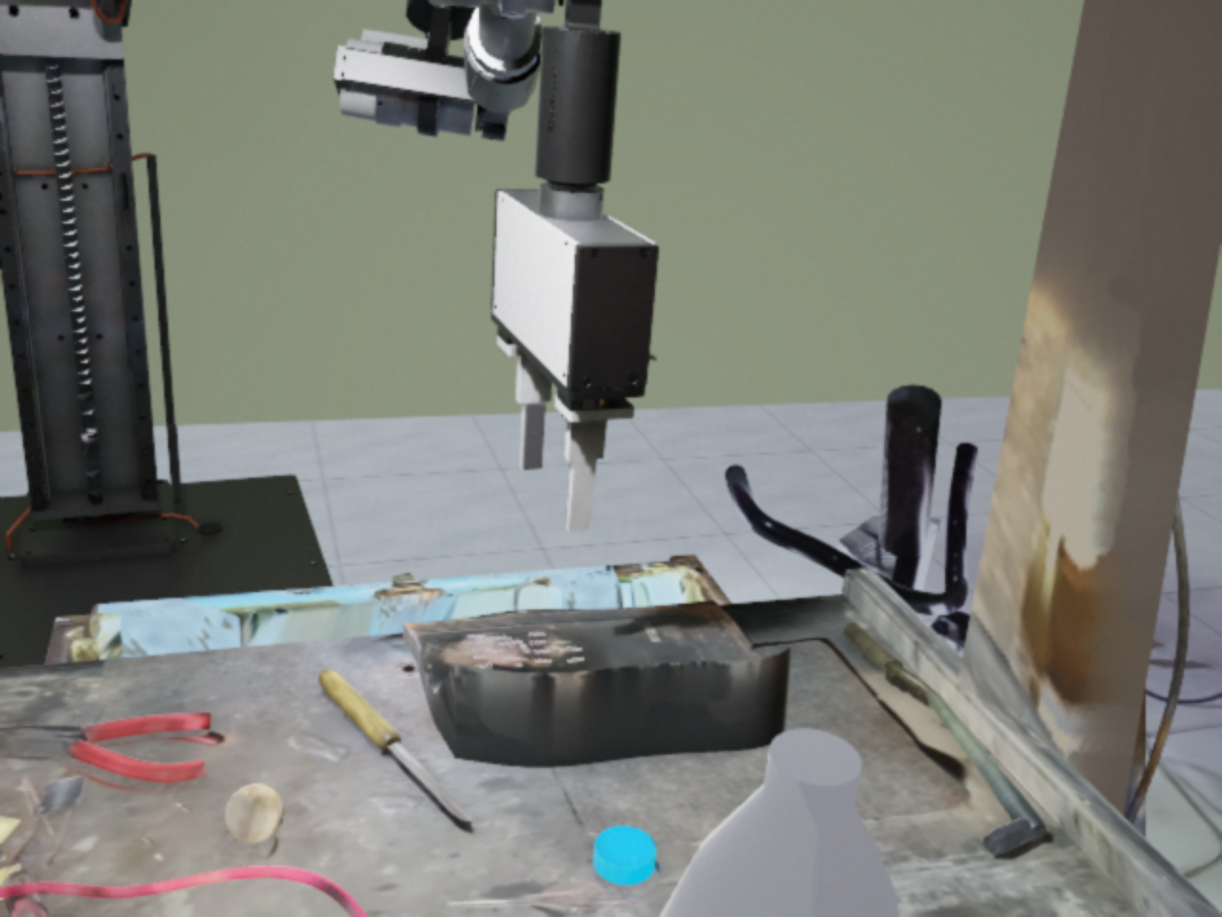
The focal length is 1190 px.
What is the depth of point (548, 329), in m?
0.647
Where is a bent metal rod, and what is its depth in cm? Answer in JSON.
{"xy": [995, 843], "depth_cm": 61.0}
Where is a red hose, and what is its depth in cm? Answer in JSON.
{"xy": [39, 887], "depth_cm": 51.9}
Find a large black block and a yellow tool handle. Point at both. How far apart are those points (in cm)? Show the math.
Large black block: pixel (697, 692), depth: about 66.7 cm
Yellow tool handle: pixel (352, 702), depth: about 67.7 cm
Gap across the image: about 19.7 cm
Depth gap = 67.7 - 66.7 = 1.0 cm
Total distance = sqrt(gap across the image^2 + depth gap^2) = sqrt(19.7^2 + 1.0^2) = 19.7 cm
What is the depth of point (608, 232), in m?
0.629
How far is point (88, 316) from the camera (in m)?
1.350
